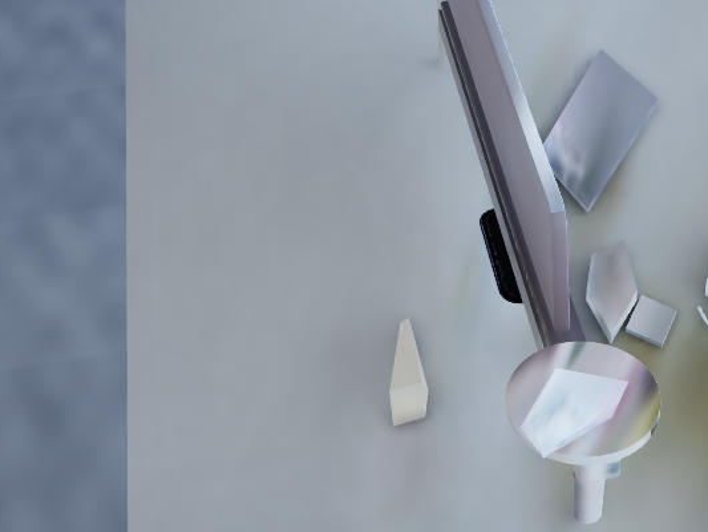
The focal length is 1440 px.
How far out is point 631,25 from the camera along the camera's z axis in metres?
2.561

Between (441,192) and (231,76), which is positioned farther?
(231,76)

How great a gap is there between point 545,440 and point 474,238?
58.3 centimetres

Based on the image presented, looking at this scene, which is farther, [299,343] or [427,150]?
[427,150]

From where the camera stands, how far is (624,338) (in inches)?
79.21

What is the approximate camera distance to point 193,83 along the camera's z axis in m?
2.547

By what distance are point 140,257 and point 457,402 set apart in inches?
22.73

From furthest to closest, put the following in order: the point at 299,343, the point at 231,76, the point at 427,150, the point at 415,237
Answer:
the point at 231,76 > the point at 427,150 > the point at 415,237 > the point at 299,343

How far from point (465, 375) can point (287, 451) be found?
0.886 feet

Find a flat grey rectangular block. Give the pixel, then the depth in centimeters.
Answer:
(607, 133), 232.3 centimeters

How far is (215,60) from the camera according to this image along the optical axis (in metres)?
2.592

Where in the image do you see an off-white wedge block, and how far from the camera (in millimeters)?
(409, 408), 1918 millimeters

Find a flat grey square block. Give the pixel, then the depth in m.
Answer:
(650, 315), 2.029 m

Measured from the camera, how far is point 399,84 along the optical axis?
8.177 ft

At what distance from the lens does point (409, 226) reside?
7.287 ft

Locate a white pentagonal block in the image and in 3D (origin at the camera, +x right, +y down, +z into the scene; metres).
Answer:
(569, 397), at (0.256, 0.156, 1.709)

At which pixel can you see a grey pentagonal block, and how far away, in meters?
(607, 285), 2.060 meters

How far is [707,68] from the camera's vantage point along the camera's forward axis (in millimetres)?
2451

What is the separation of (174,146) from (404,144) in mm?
387

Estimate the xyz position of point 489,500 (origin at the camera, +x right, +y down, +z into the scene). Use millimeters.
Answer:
(172, 298, 1828)

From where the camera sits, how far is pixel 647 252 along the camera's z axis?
2.135 m

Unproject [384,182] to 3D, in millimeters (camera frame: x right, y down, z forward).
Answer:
(49, -133, 2303)
